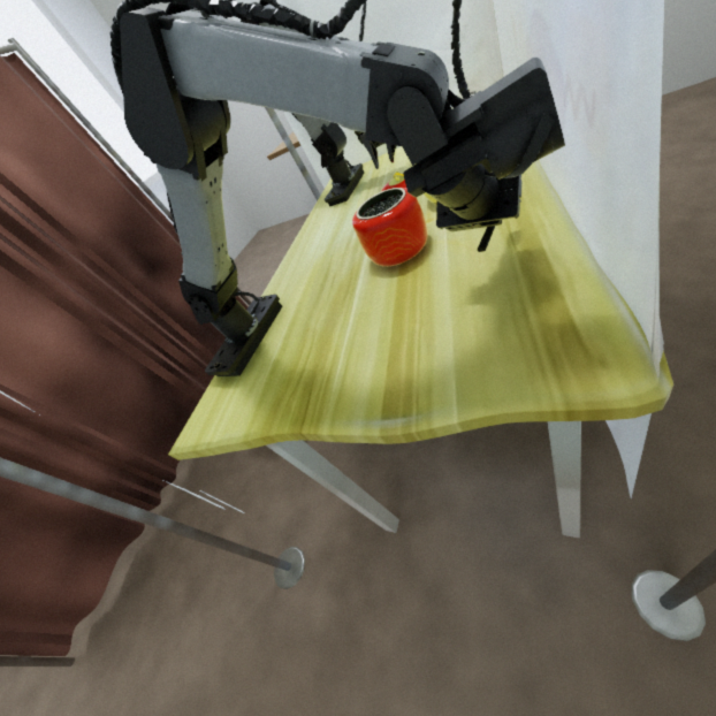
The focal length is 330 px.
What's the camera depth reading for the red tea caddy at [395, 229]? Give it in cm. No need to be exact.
55 cm or so.
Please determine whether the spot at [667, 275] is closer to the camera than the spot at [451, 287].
No.
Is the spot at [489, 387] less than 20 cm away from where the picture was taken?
No.
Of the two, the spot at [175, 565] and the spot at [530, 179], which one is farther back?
The spot at [175, 565] is the farther one.
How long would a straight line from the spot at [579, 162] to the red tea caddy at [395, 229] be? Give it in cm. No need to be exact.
~27 cm
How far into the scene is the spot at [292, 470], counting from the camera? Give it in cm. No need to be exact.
It's about 137 cm away.
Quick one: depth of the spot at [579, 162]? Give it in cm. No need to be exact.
39 cm, roughly.
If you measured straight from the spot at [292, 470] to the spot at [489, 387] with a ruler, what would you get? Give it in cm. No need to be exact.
Somewhere around 117 cm.
